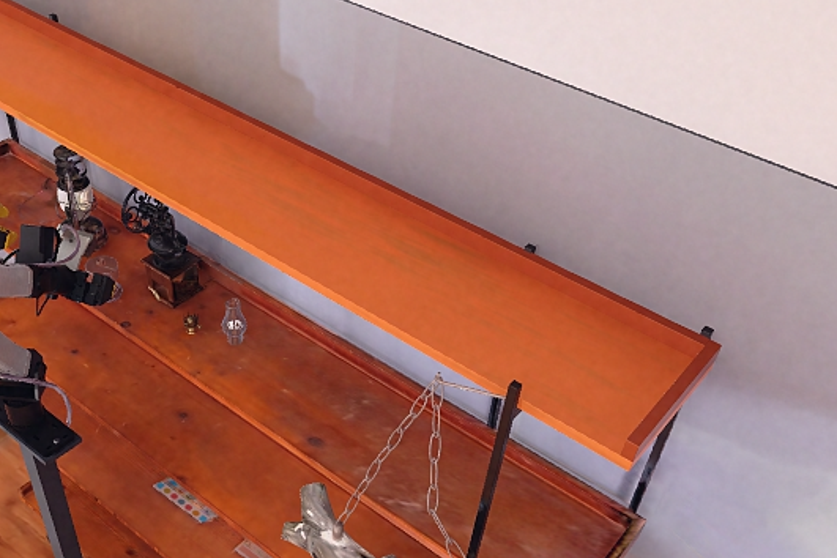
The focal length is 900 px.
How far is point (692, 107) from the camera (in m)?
1.139
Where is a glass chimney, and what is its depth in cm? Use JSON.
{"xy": [230, 323], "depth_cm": 180.6}
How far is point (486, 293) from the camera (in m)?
1.370
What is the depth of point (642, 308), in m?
1.315
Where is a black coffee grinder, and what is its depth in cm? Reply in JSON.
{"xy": [174, 273], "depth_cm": 188.4}
